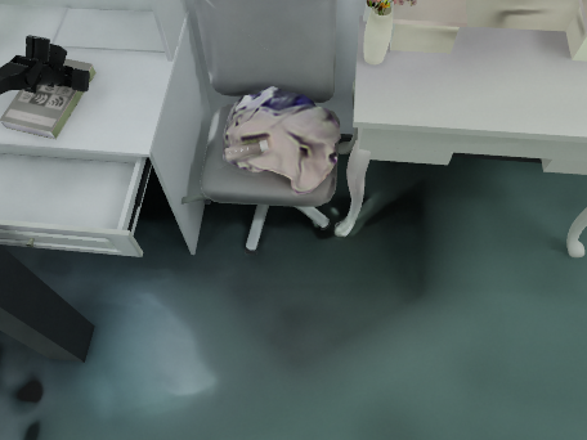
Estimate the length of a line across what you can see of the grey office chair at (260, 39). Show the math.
Actual size ≈ 46.2 cm
Edge pixels: (201, 36), (335, 43)
Size in pixels = √((335 - 201)² + (43 - 36)²) = 134 px
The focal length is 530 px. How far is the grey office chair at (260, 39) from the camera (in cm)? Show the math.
Depth = focal length · actual size / size in pixels = 530 · 46.2 / 134 = 182.7 cm
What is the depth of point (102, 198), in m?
1.613
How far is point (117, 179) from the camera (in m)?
1.645
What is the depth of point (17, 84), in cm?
135.5
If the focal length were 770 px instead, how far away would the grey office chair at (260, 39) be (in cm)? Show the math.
Depth = focal length · actual size / size in pixels = 770 · 46.2 / 134 = 265.5 cm
